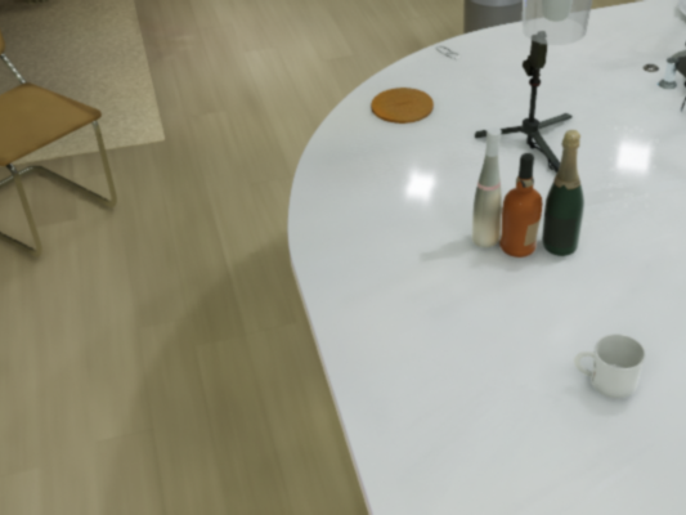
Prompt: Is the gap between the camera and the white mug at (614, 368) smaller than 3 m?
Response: Yes

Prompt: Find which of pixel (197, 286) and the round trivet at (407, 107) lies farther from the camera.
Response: pixel (197, 286)

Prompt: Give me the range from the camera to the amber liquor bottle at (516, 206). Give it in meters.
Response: 2.1

